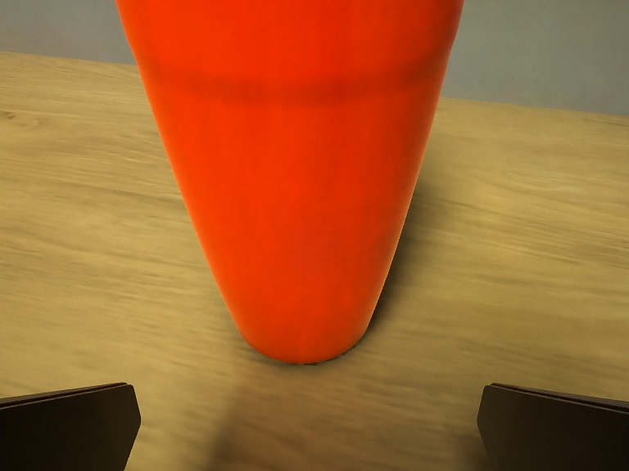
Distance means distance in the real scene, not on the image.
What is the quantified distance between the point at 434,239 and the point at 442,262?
15 mm

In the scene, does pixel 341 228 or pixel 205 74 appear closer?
pixel 205 74

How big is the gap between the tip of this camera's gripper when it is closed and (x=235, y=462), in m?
0.05

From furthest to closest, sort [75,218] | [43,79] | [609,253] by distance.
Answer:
1. [43,79]
2. [75,218]
3. [609,253]

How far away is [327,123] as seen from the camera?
0.332 feet

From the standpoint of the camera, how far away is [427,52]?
0.10 m

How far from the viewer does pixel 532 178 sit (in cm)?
25.9

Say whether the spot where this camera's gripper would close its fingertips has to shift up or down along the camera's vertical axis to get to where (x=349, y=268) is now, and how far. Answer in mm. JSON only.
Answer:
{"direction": "up", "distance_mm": 27}

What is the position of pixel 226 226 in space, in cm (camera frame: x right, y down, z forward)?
(-2.2, -0.2, 12.7)

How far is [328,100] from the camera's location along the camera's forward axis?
0.320 ft

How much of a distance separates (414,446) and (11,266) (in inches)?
6.85

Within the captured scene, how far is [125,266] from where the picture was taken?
21.1 cm

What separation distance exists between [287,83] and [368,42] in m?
0.02

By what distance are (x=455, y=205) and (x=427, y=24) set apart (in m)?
0.15

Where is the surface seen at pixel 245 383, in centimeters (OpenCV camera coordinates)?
(-2.3, 4.8, 16.8)

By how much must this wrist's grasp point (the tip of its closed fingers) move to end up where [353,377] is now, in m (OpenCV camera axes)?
(0.014, 0.011, 0.059)

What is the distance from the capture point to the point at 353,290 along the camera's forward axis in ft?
0.48

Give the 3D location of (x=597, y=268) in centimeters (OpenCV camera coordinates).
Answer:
(11.5, 1.3, 20.8)

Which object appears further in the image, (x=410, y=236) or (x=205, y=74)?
(x=410, y=236)

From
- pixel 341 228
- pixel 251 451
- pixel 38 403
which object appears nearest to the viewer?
pixel 38 403

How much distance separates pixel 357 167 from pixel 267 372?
0.09m

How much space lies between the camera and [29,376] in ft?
0.56

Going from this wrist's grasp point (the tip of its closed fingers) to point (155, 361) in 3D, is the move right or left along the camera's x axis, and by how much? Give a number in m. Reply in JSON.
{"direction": "left", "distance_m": 0.053}

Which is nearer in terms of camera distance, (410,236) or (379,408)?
(379,408)

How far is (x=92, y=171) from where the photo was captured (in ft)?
0.88

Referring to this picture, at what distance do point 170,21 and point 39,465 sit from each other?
7.5 centimetres

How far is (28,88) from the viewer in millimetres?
349
